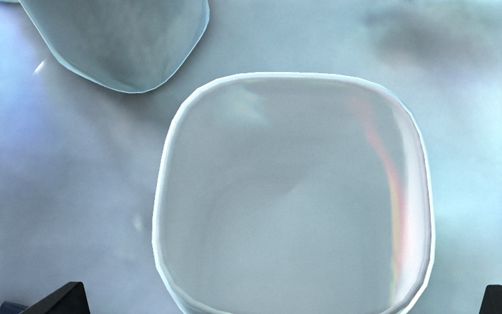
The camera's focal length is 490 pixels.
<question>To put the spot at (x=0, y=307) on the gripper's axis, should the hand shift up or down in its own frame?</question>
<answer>down</answer>
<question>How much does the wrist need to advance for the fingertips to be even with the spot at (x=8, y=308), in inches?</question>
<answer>approx. 2.3 inches</answer>
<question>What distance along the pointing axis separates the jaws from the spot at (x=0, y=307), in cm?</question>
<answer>approx. 5.9 centimeters</answer>
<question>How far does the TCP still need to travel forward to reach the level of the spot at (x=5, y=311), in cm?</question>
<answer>approx. 5.8 centimeters</answer>
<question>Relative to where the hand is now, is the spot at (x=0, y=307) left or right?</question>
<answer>left</answer>
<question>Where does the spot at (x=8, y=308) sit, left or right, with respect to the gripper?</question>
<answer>left</answer>
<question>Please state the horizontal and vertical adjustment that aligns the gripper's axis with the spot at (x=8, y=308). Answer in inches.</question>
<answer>left by 4.2 inches; down by 2.6 inches</answer>
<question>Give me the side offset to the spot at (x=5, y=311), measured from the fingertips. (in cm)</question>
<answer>left by 10.9 centimeters</answer>
